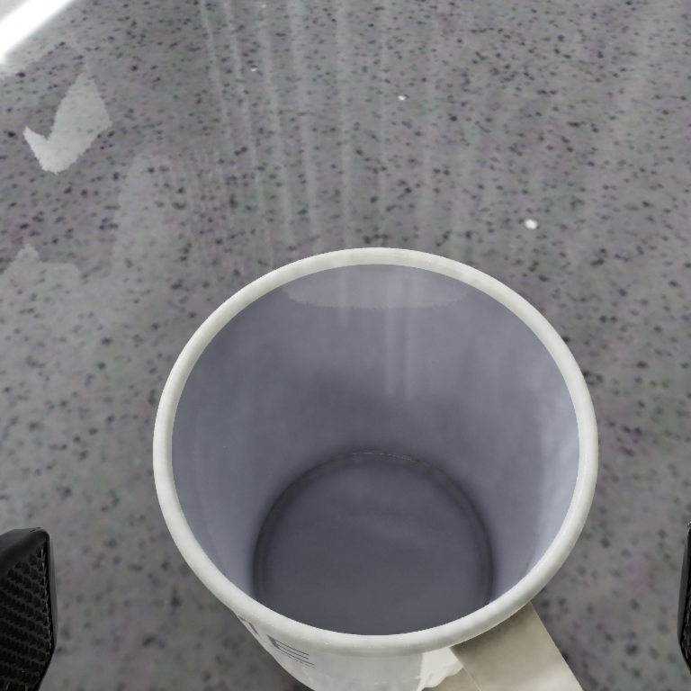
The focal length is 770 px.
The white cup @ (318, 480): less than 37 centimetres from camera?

yep

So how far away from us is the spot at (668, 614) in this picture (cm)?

21.6 centimetres

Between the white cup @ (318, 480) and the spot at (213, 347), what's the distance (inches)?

3.5 inches

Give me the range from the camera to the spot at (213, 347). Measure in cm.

15.8 centimetres

